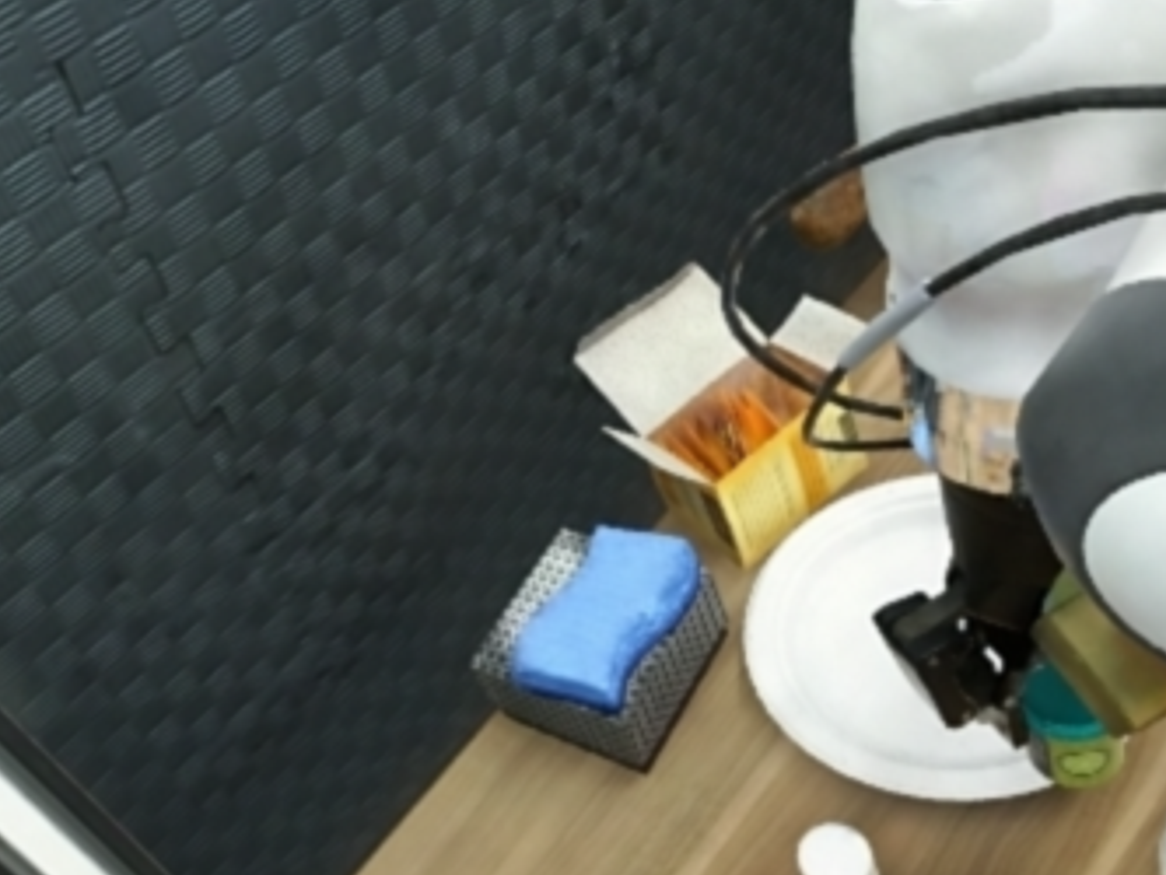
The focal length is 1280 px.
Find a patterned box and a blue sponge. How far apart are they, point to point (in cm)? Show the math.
Patterned box: pixel (702, 621), depth ≈ 74.1 cm
Blue sponge: pixel (586, 663), depth ≈ 69.4 cm
Offset across the image ≈ 7.5 cm
Depth offset = 74.1 - 69.4 = 4.7 cm
Total distance = √(offset across the image² + depth offset²) = √(7.5² + 4.7²) = 8.9 cm
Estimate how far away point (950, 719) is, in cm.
48.2
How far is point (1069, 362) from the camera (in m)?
0.260
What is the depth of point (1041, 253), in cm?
32.5
